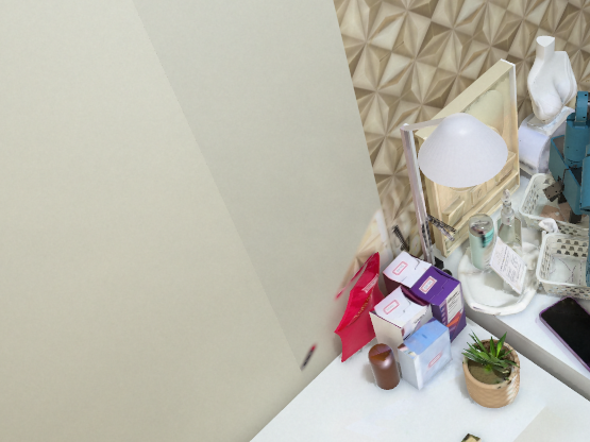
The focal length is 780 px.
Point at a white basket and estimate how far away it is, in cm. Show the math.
Pixel: (560, 270)
Endpoints: (573, 296), (583, 235)
Span in pixels = √((583 − 573)² + (296 − 235)²) = 62 px
Physical span ≈ 12.2 cm
Depth = focal length × physical span / span in pixels = 780 × 12.2 / 62 = 153.5 cm
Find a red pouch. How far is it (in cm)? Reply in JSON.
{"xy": [349, 326], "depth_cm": 153.2}
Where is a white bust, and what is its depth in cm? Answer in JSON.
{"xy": [558, 81], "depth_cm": 159.1}
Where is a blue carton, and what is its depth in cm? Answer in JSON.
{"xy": [414, 356], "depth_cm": 145.6}
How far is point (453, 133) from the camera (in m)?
1.03
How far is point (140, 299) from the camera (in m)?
1.16
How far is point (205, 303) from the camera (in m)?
1.26
